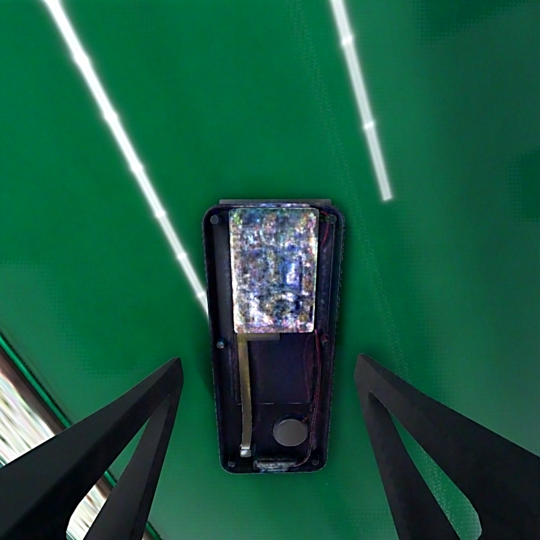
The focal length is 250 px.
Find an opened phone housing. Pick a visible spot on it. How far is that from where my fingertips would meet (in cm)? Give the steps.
Where the fingertips would meet: pixel (268, 366), depth ≈ 11.0 cm
Opened phone housing: pixel (256, 361), depth ≈ 11.5 cm
Forward = object depth − fingertip depth = 11.5 − 11.0 = 0.5 cm
Right of the fingertips ≈ -0.6 cm
Down from the fingertips ≈ 0.0 cm
Total distance = √(forward² + right² + down²) = √(0.5² + (-0.6)² + 0.0²) = 0.8 cm
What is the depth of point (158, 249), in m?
0.11
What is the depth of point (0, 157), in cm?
9.6
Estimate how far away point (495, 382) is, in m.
0.13
